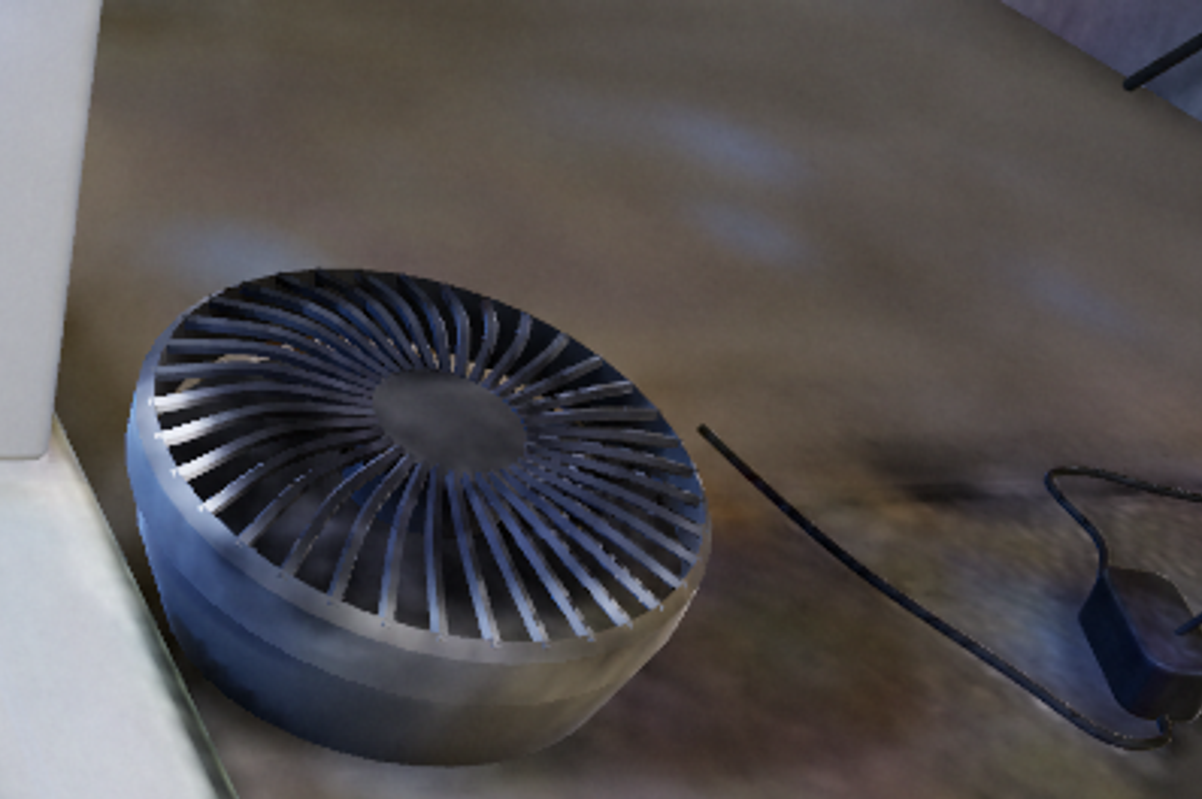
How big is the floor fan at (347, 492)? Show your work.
Actual size ≈ 19.2 cm
Edge pixels: (136, 387), (659, 648)
Size in pixels = √((659 − 136)² + (648 − 387)²) = 585 px
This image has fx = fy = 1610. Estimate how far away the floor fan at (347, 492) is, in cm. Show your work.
Depth = focal length × actual size ÷ size in pixels = 1610 × 19.2 ÷ 585 = 52.8 cm
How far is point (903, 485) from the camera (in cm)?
82.7
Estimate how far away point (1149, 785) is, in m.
0.667
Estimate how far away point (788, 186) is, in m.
1.174
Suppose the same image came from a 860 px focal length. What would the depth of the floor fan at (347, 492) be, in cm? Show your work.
Depth = focal length × actual size ÷ size in pixels = 860 × 19.2 ÷ 585 = 28.2 cm
